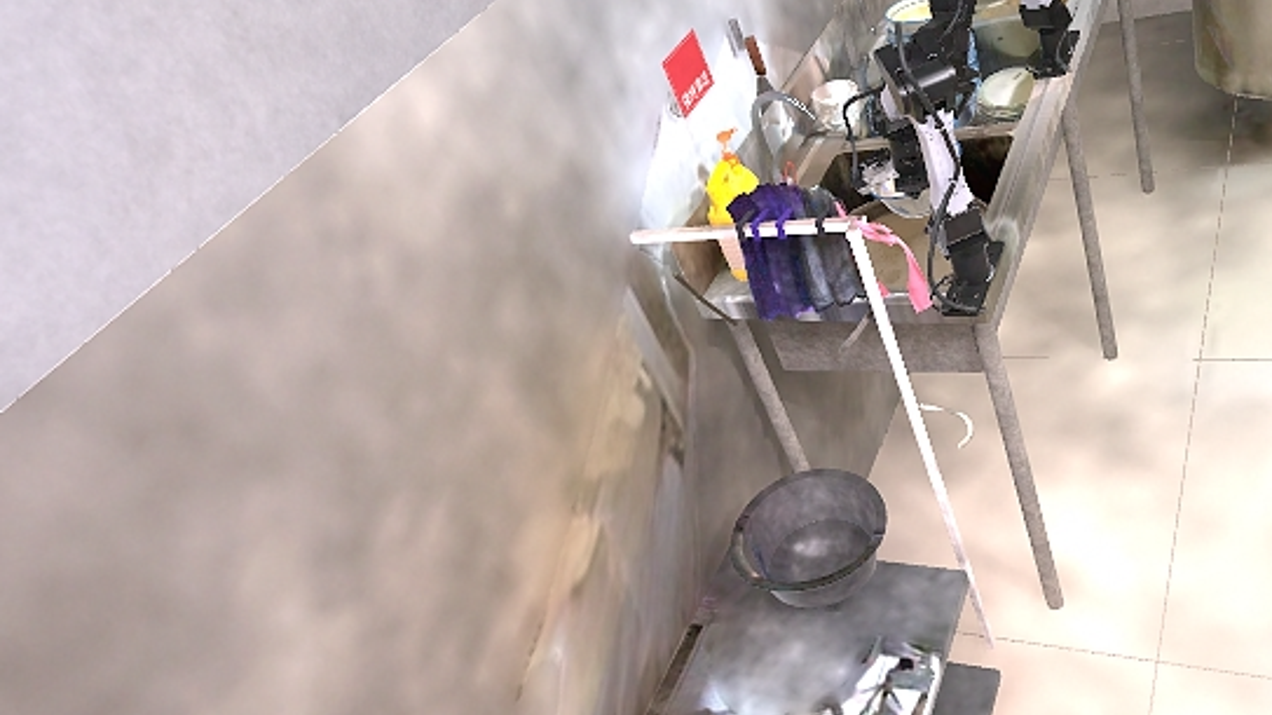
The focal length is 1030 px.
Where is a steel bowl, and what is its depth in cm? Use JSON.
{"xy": [816, 549], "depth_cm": 204.4}
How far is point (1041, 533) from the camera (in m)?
2.13
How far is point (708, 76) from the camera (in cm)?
208.2
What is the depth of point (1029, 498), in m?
2.07
